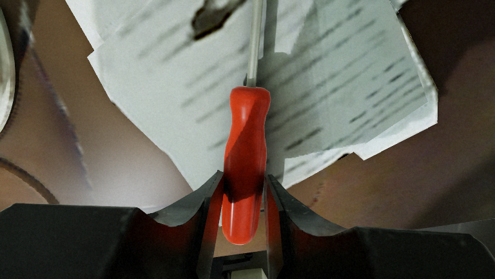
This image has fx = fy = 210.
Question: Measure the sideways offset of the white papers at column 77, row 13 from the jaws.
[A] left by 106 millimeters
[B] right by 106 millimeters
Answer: A

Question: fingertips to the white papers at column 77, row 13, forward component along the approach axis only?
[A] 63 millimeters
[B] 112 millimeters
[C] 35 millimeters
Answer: A

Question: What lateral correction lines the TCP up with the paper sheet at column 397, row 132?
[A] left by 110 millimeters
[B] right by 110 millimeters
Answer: B

